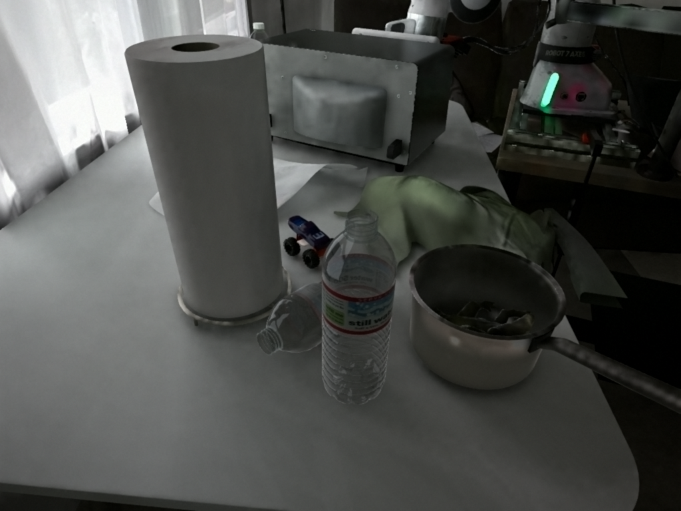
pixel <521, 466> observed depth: 394 mm.
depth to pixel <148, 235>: 686 mm.
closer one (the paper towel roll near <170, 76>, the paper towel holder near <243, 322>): The paper towel roll.
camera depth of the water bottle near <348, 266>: 352 mm.
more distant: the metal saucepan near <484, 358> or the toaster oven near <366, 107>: The toaster oven.
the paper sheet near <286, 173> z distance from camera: 829 mm.
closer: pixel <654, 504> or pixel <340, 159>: Pixel <340, 159>.
